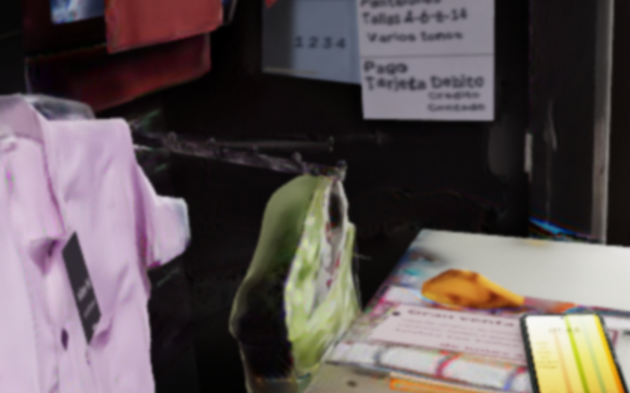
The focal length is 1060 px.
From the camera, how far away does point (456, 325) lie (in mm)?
1069

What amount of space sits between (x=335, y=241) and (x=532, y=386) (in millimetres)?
253

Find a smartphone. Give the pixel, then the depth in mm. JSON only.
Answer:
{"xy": [566, 352], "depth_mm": 982}

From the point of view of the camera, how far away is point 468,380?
3.175ft

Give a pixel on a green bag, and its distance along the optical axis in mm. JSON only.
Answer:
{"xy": [304, 301], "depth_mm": 1030}

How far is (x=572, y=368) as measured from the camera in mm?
954

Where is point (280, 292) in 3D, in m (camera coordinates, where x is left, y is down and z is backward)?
(0.033, 0.093, -1.020)

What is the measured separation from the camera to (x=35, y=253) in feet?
2.635

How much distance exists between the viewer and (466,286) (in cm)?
111.3

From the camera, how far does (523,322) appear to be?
1043 millimetres

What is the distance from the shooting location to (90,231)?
3.095 feet

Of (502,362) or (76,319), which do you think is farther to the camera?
(502,362)

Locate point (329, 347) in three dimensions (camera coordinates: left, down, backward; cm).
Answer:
(-1.5, 15.2, -105.9)

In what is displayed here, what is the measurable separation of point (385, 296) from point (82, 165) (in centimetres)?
38.6

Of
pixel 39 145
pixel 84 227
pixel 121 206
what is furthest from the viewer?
pixel 121 206

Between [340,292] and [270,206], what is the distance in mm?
125

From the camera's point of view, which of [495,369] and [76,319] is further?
[495,369]

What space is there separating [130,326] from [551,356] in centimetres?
39.8

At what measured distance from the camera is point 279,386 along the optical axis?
1041mm
